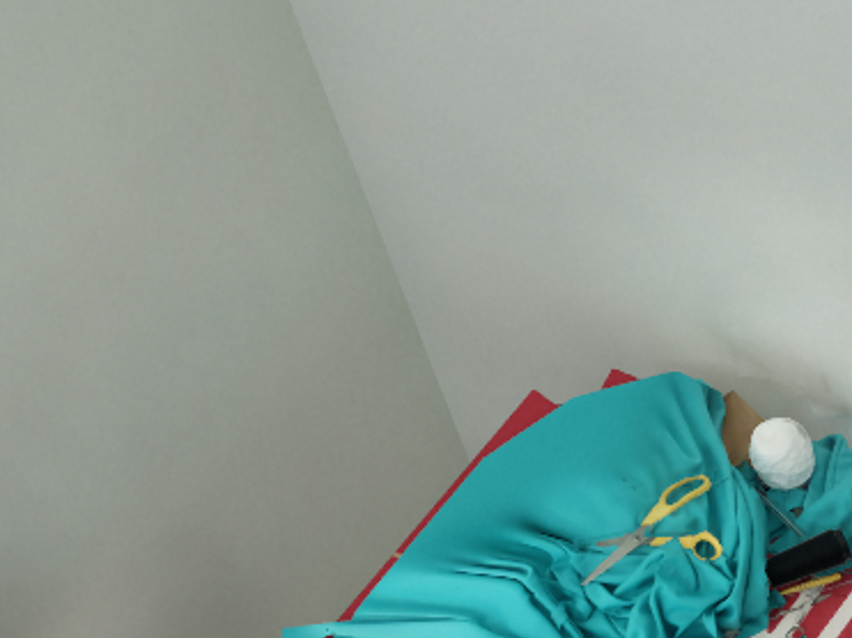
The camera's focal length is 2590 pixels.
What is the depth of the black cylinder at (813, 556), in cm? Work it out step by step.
Real span ≈ 10.9 cm
Endpoints: (767, 578), (846, 541)
Apparent span = √((846 - 767)² + (578 - 541)²) = 87 px
Depth = focal length · real span / apparent span = 2590 · 10.9 / 87 = 324.5 cm
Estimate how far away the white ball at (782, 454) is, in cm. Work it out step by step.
Real span ≈ 9.2 cm
Endpoints: (766, 422), (798, 486)
Apparent span = √((798 - 766)² + (486 - 422)²) = 72 px
Depth = focal length · real span / apparent span = 2590 · 9.2 / 72 = 330.9 cm
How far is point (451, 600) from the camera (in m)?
3.265
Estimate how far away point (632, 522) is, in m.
3.253
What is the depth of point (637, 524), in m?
3.259
